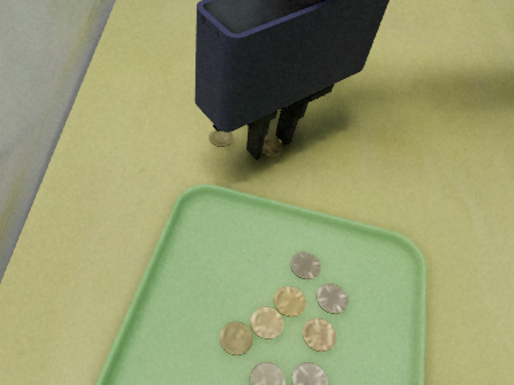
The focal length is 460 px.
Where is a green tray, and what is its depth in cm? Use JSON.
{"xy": [222, 241], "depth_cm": 37.4}
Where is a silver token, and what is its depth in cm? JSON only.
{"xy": [333, 294], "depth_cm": 34.5}
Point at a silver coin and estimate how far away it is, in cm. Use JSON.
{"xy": [304, 269], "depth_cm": 35.7}
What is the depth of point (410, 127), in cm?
45.9
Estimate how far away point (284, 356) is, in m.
0.319
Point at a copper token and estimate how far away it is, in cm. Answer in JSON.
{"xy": [323, 334], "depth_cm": 32.6}
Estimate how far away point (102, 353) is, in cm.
32.0
